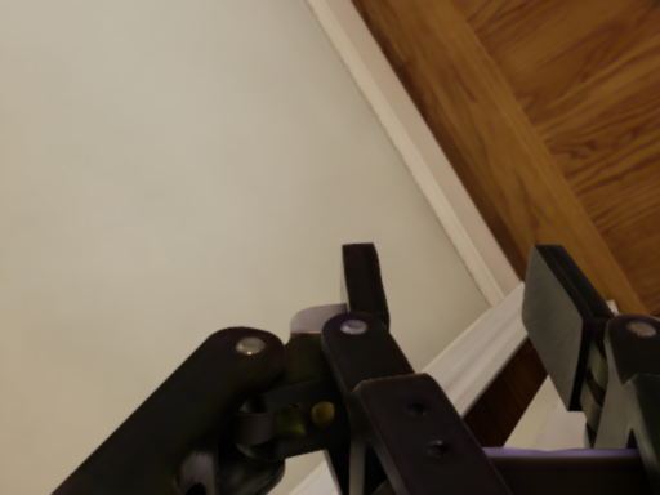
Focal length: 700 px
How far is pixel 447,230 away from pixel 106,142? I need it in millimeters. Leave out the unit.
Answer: 556
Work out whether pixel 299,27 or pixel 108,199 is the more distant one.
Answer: pixel 299,27
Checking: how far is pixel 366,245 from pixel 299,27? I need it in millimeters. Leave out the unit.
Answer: 879
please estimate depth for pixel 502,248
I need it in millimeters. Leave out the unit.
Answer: 1109
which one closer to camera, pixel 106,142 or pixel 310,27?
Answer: pixel 106,142
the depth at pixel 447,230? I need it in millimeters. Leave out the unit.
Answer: 1010
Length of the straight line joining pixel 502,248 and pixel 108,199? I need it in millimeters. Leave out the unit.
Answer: 711
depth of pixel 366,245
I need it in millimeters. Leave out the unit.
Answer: 164
